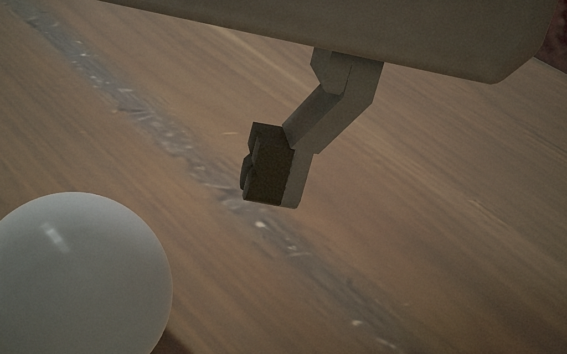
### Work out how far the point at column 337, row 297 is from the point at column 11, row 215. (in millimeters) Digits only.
131

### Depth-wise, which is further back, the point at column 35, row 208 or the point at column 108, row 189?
point at column 108, row 189

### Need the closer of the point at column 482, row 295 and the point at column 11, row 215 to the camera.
point at column 11, row 215

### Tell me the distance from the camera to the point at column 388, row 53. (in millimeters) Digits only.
230

